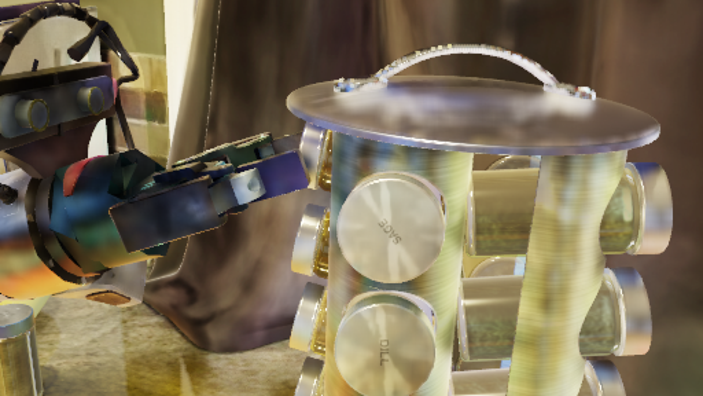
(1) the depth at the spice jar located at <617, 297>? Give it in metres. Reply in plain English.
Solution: It's roughly 0.300 meters from the lens.
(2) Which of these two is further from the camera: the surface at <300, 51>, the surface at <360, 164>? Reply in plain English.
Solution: Looks like the surface at <300, 51>.
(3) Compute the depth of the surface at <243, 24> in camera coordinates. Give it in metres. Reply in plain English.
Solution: 0.704 meters from the camera.
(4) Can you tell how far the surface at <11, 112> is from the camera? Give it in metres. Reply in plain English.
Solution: Looks like 0.351 meters.
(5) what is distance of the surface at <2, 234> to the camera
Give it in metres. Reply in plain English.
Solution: Depth: 0.376 meters.
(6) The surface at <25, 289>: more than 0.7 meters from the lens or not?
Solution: No
